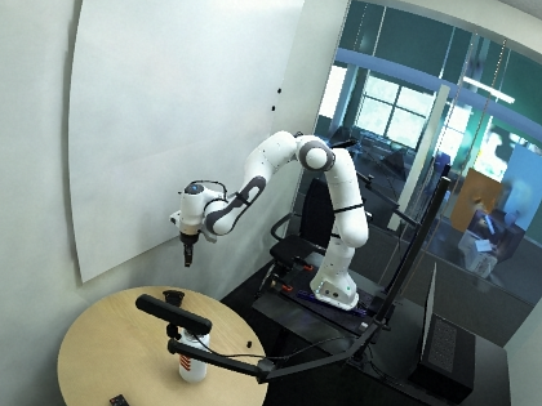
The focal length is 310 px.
What's the camera depth reading for the black remote control located at (120, 402)?
Options: 37.1 cm | 245.9 cm | 130.9 cm | 69.7 cm
69.7 cm
Depth check: is the black desk located at (398, 338) in front of the laptop computer located at (448, 362) from the camera's point of view?
Options: Yes | No
No
Camera-to-pixel (248, 27) range?
Options: 57.4 cm | 122.7 cm | 26.9 cm
122.7 cm
depth from camera for pixel (225, 40)
Options: 440.3 cm | 225.1 cm | 58.9 cm | 115.1 cm
115.1 cm
From the camera, how far is pixel (257, 266)?
Options: 460.0 cm | 260.5 cm | 812.3 cm | 147.5 cm
260.5 cm
Verify: pixel (9, 30) has smaller depth from the camera than pixel (302, 56).
Options: No | Yes
Yes
what is distance of pixel (454, 397) to the camera
Options: 175.8 cm | 82.4 cm
82.4 cm
